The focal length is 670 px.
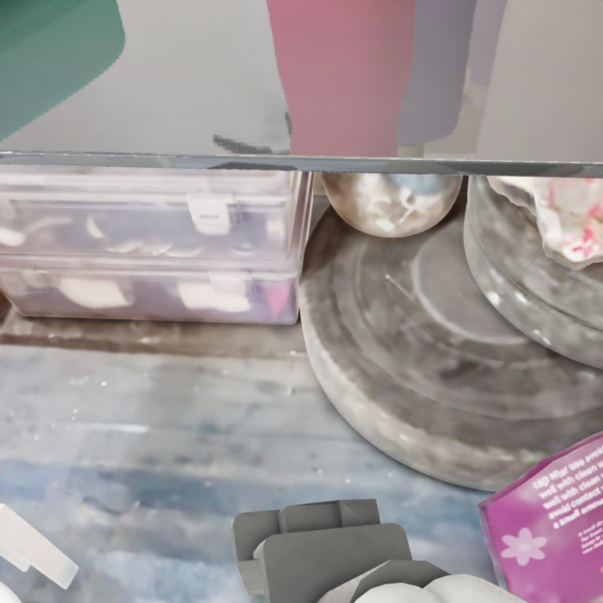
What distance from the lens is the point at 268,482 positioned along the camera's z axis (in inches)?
16.75

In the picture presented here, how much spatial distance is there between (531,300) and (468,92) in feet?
0.725

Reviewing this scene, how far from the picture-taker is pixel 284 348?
0.489 metres

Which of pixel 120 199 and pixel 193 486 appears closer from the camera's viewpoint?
pixel 120 199

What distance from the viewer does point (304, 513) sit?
299 millimetres

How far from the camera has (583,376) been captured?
1.293 feet

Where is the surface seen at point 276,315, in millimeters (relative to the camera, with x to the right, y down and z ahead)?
(-18, 10, 488)

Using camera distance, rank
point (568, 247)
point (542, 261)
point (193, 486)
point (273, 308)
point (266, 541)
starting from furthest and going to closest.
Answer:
point (273, 308) > point (193, 486) > point (542, 261) > point (568, 247) > point (266, 541)

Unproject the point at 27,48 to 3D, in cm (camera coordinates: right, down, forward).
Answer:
(-9.4, -8.6, 22.9)

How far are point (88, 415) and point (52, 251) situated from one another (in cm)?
11.6

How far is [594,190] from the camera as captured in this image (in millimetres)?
325

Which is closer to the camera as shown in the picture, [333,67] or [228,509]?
[333,67]

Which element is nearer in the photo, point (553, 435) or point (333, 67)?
point (333, 67)

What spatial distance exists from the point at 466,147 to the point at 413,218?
266 millimetres

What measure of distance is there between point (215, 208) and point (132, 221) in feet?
0.204

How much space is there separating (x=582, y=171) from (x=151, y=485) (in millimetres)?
343

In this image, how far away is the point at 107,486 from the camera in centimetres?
43.3

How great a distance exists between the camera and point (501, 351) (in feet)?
1.336

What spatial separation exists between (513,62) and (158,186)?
0.224 meters

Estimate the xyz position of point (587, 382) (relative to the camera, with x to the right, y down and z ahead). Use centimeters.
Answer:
(16.7, 4.7, 39.1)

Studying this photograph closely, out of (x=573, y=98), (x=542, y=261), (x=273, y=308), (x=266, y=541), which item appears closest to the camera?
(x=573, y=98)

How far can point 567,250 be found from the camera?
33.0cm

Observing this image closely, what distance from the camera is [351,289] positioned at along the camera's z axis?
450 millimetres
